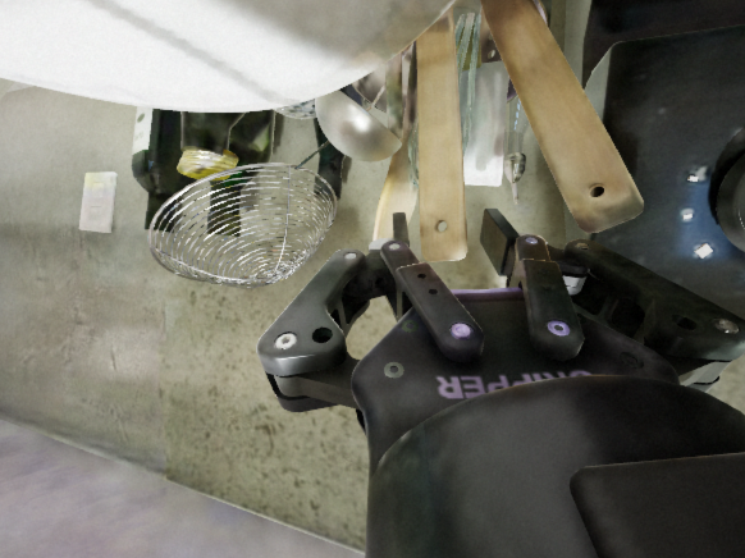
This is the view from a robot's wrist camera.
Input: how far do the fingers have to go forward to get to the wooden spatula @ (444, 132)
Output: 27 millimeters.
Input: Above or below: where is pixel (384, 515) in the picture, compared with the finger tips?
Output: Below.
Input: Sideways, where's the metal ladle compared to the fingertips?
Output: Left by 48 millimeters.
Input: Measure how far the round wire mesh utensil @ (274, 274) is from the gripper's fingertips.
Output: 140 millimeters.
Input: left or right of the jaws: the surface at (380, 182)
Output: Left.
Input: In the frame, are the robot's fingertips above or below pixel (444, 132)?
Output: Below.
